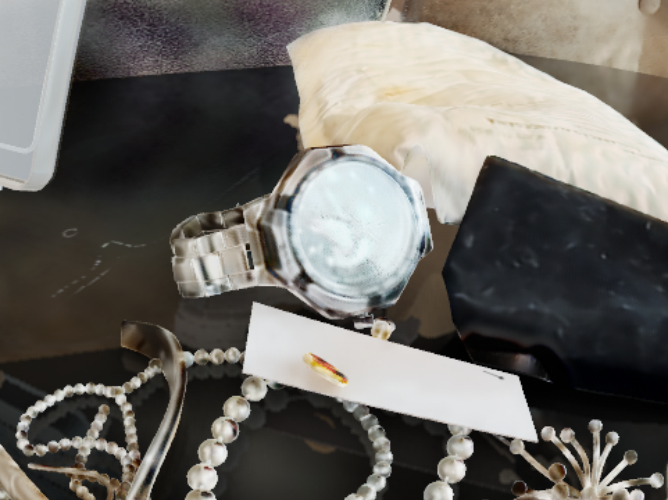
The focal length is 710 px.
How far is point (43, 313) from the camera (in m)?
0.208
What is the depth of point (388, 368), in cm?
17.2
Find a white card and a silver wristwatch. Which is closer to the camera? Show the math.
White card: at (438, 399), depth ~ 16.0 cm
Silver wristwatch: at (343, 236), depth ~ 19.4 cm
Compare the depths: 16.0 < 19.4
Closer to the camera: white card
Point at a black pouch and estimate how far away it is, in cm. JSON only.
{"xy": [610, 303], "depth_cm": 17.6}
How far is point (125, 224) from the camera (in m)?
0.262
